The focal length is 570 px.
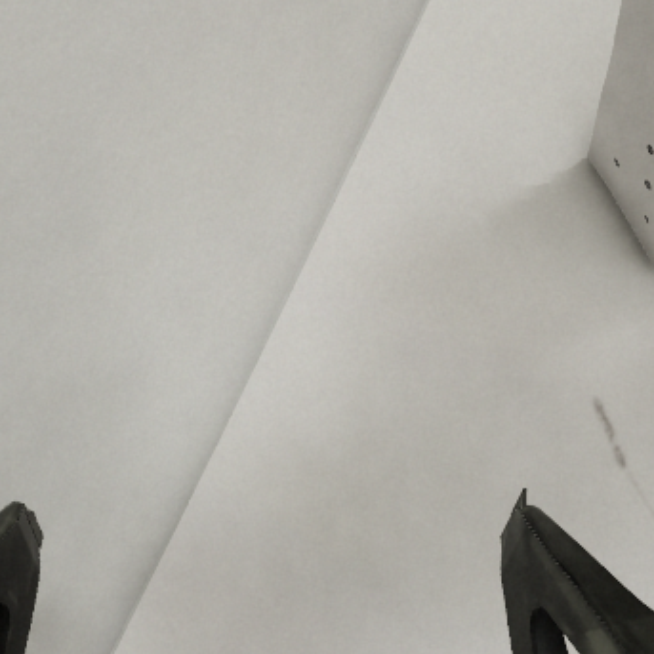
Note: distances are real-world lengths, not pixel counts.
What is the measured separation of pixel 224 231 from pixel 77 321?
0.077 meters

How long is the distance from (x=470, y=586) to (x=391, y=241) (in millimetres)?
174

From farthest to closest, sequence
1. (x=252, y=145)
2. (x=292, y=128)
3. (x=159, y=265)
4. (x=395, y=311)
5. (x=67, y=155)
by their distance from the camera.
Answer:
(x=395, y=311) → (x=292, y=128) → (x=252, y=145) → (x=159, y=265) → (x=67, y=155)

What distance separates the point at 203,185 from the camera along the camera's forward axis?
200 millimetres

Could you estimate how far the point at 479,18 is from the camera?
29.8 cm

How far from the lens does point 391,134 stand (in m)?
0.299

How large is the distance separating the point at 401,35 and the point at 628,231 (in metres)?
0.168

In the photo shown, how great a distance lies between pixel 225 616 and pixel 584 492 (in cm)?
19.1

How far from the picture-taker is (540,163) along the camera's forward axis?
0.273m

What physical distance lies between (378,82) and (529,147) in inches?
3.57

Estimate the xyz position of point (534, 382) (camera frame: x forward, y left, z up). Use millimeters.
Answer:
(254, -98, -26)

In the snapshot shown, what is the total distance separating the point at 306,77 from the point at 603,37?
0.186 metres

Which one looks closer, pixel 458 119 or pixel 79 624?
pixel 79 624

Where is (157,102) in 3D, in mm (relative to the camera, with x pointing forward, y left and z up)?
(162, 52, 71)

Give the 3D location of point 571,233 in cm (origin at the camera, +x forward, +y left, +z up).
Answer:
(26.2, -12.2, 4.5)

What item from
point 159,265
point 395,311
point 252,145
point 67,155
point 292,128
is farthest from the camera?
point 395,311

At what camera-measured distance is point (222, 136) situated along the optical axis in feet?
0.650

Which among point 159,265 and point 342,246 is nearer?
point 159,265

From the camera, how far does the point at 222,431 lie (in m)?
0.294

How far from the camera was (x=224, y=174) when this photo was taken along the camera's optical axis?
0.209 metres

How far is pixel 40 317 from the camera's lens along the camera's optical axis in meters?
0.154

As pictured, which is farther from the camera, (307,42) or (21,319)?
(307,42)

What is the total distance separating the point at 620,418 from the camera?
0.239m
